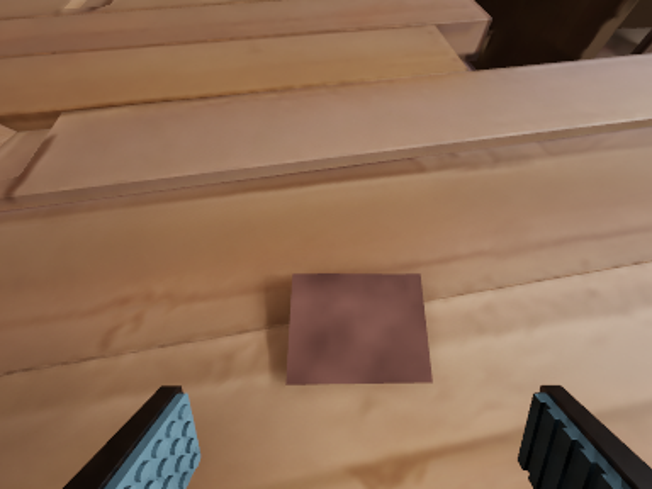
Could you estimate how far the wooden plank near x=46, y=39 is from the camera? Tell me briefly. Answer: 12.8 inches, roughly.
What's the depth to pixel x=296, y=430? Tell me briefly. Answer: The camera is 4.3 inches from pixel x=296, y=430.
How far into the scene is pixel x=331, y=224, counting from the camera? Tell me briefly. Answer: Somewhere near 6.3 inches.
What's the range from the camera to pixel x=191, y=427? Tell me briefly. Answer: It's 2.6 inches away.
From the camera's point of view, is pixel x=491, y=107 more than 20 inches away? Answer: no
Give an estimate of the distance between the wooden plank near x=46, y=39 and pixel x=331, y=224. Tell me briefly. Answer: 16.5 inches
